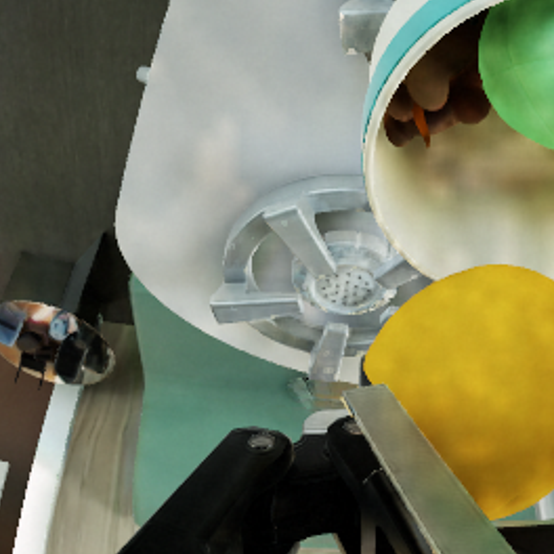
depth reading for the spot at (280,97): 0.259m
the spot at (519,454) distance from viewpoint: 0.123m
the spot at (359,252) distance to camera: 0.311m
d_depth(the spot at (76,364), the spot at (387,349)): 1.717m
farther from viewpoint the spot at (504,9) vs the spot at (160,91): The spot at (160,91)
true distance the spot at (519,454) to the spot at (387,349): 0.038m
